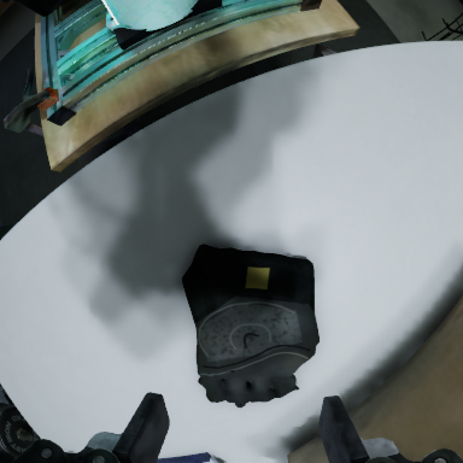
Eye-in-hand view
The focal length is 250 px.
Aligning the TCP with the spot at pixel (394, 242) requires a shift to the right.
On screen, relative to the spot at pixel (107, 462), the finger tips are higher.
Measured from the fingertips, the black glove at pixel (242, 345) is 4 in away.
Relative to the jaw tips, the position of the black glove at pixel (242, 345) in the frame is higher.
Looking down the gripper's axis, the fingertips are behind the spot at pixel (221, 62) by 10 in.
